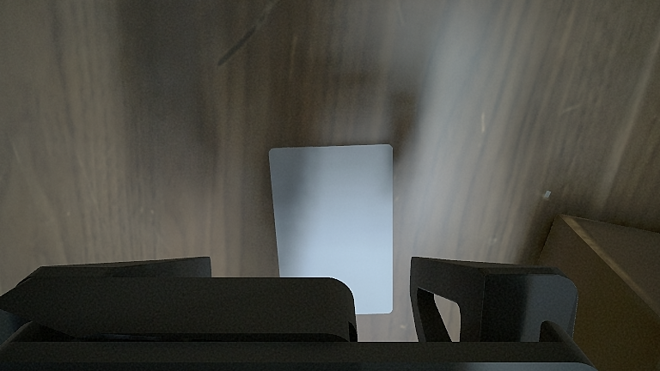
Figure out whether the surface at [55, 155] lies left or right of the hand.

left

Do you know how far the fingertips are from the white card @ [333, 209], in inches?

2.0

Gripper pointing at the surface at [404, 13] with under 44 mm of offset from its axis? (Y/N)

N

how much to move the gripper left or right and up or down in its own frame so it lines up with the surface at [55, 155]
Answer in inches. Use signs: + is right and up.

-4.6, 1.3

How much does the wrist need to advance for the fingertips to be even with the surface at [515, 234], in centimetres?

5.2

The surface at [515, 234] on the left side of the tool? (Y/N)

N

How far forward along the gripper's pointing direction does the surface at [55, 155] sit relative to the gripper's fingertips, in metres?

0.052

